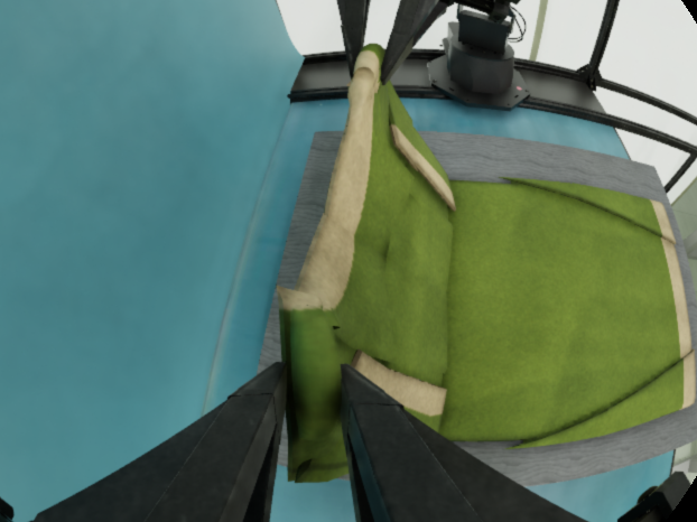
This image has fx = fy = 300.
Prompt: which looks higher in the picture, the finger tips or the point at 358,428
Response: The finger tips.

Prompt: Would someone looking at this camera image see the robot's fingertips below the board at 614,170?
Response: Yes.

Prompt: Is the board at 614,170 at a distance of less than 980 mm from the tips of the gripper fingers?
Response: Yes.

